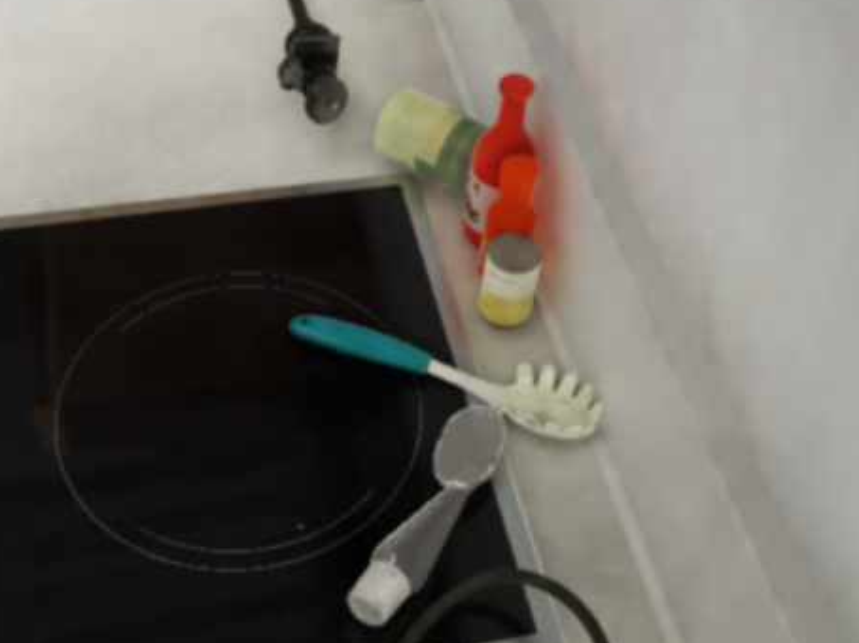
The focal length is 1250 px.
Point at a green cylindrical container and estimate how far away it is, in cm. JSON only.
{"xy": [426, 144], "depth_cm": 70.2}
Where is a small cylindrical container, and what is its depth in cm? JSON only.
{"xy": [511, 267], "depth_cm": 62.6}
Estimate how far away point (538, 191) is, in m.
0.668
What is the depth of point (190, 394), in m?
0.614
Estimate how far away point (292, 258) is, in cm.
67.6
